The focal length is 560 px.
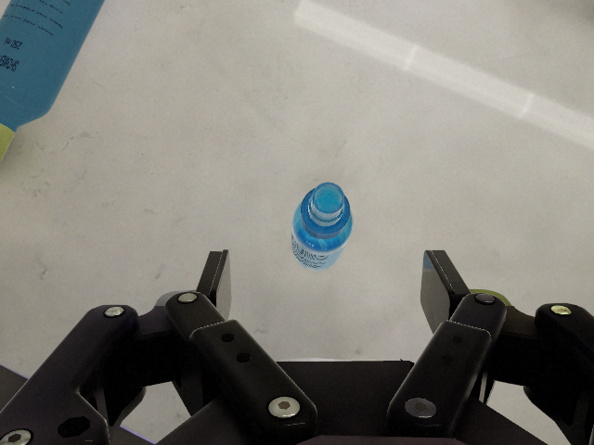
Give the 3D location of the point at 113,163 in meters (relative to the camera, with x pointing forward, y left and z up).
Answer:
(0.359, 0.119, 0.038)

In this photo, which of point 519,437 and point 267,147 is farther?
point 267,147

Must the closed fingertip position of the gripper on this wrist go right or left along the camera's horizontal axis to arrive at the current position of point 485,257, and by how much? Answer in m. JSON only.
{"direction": "right", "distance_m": 0.108}

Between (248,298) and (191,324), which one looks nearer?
(191,324)

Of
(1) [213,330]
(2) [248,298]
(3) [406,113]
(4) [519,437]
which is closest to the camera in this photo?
(4) [519,437]

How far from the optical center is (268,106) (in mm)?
368

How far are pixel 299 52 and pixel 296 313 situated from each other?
17.5 cm

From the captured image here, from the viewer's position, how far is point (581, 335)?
0.14 meters

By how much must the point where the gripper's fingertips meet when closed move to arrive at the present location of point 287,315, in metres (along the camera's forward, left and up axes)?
(0.134, 0.017, -0.041)

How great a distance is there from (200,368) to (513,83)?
32.1 cm

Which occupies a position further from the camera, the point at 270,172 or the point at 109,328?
the point at 270,172

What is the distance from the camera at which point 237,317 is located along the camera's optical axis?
0.34m

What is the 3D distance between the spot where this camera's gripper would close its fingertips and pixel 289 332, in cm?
14.2

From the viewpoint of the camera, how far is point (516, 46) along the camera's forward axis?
0.38 metres

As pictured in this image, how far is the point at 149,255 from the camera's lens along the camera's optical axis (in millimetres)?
347

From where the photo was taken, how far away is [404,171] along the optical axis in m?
0.36

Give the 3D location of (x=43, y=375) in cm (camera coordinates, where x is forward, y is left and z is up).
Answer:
(12.1, 5.5, -3.3)

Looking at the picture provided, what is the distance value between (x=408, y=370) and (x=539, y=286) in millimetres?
251

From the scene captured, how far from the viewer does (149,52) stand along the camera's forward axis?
375 mm

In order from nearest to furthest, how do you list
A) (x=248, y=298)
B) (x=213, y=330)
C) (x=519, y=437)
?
(x=519, y=437), (x=213, y=330), (x=248, y=298)

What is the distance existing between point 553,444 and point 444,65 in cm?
24.7

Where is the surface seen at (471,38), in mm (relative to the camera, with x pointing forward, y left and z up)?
(378, -119, 126)

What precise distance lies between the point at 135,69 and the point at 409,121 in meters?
0.19

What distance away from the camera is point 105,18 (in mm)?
381

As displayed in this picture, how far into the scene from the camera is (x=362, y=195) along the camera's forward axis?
35.6 cm

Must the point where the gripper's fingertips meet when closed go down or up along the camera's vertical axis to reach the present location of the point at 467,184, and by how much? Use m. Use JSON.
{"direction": "up", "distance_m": 0.040}

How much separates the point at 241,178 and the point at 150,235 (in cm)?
6.8
